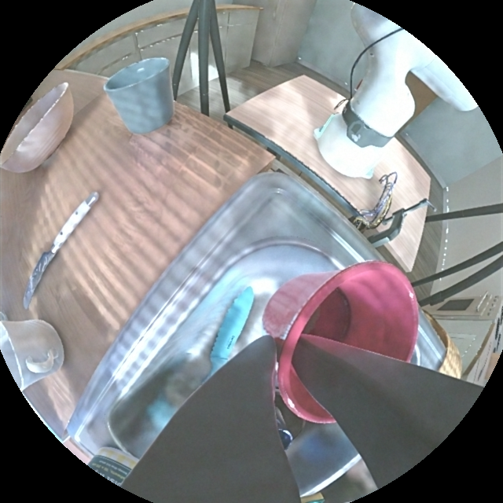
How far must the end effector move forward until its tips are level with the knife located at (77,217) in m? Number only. 0.047
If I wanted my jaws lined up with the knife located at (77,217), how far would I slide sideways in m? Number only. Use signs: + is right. -0.227
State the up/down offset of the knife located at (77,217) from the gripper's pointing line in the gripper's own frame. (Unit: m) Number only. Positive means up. 0.101
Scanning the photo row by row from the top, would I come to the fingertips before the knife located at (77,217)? no
